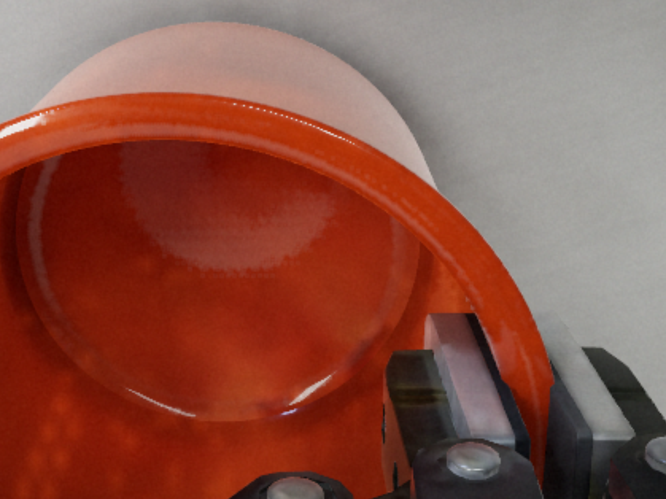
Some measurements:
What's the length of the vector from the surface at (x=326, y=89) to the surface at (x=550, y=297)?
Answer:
76 mm or so.
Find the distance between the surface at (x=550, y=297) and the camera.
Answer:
Estimated at 230 mm.
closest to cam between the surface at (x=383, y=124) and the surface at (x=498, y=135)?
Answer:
The surface at (x=383, y=124) is closer.
